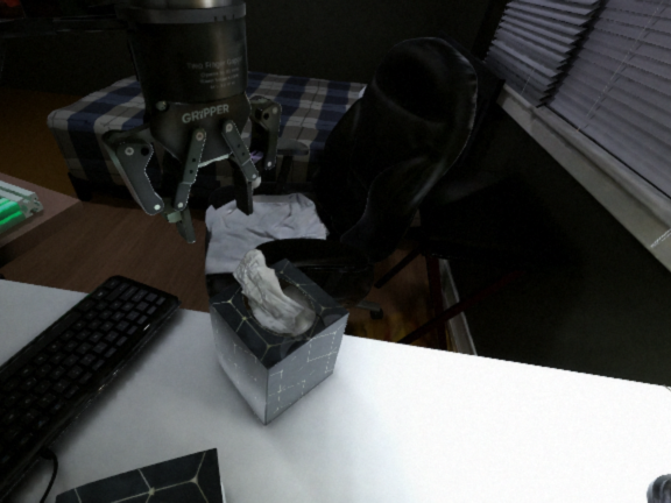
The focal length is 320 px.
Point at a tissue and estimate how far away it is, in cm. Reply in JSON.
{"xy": [251, 280], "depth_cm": 36.6}
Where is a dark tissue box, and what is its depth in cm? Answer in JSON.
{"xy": [298, 338], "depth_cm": 32.6}
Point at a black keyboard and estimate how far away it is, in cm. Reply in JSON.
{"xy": [5, 412], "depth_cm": 36.1}
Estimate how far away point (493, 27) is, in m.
1.410
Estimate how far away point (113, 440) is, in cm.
36.4
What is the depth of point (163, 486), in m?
0.230
